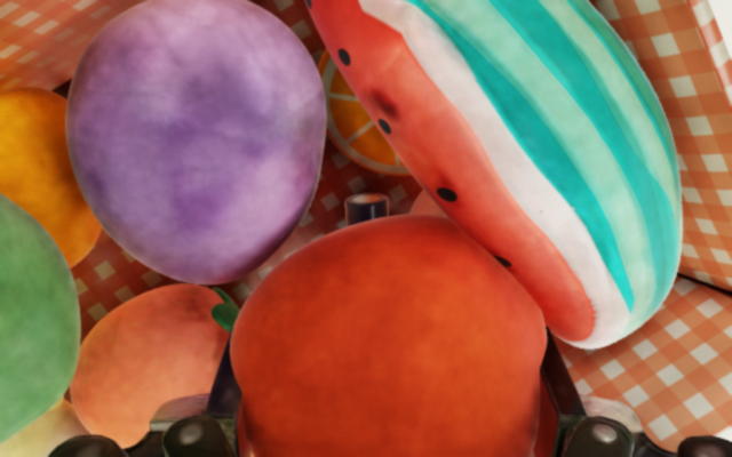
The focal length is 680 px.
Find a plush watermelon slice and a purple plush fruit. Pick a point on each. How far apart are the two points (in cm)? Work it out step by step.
Plush watermelon slice: pixel (451, 98), depth ≈ 13.4 cm
Purple plush fruit: pixel (211, 157), depth ≈ 15.0 cm
Difference across the image ≈ 5.2 cm
Depth difference = 15.0 − 13.4 = 1.6 cm
Straight-line distance = √(difference across the image² + depth difference²) = √(5.2² + 1.6²) = 5.4 cm
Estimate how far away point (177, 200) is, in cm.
15.1
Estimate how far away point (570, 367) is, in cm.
19.7
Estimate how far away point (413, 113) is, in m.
0.140
